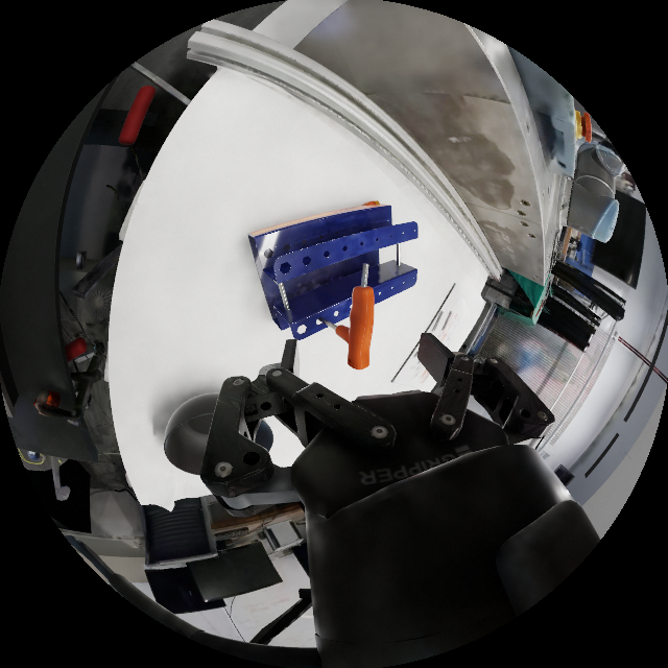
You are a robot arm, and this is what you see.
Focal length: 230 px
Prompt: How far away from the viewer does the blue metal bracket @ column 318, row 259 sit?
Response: Approximately 21.0 cm

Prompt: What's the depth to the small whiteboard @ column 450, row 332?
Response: Approximately 63.5 cm

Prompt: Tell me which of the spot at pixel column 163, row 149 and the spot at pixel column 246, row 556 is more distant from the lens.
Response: The spot at pixel column 246, row 556

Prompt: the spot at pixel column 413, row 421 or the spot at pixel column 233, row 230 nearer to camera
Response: The spot at pixel column 413, row 421

